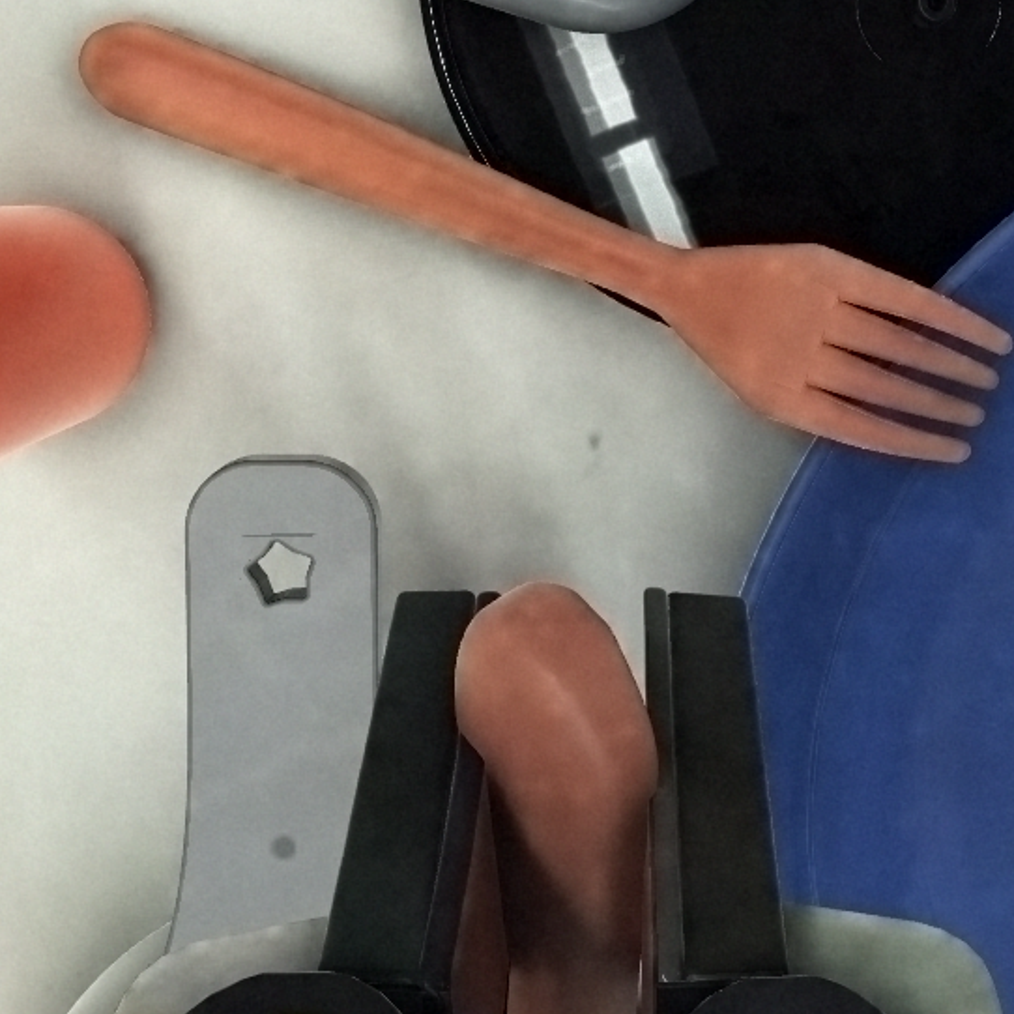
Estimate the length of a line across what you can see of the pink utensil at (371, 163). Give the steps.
Real size ~ 12.8 cm
Edges: (80, 49), (856, 355)
Size in the image = sqrt((856 - 80)**2 + (355 - 49)**2) = 834 px
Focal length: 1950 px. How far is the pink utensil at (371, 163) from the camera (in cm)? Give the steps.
Depth = focal length * real size / size in the image = 1950 * 12.8 / 834 = 29.9 cm
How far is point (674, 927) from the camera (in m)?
0.10
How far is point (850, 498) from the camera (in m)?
0.30
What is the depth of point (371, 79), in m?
0.31
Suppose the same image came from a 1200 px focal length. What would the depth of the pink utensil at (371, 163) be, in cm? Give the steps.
Depth = focal length * real size / size in the image = 1200 * 12.8 / 834 = 18.4 cm
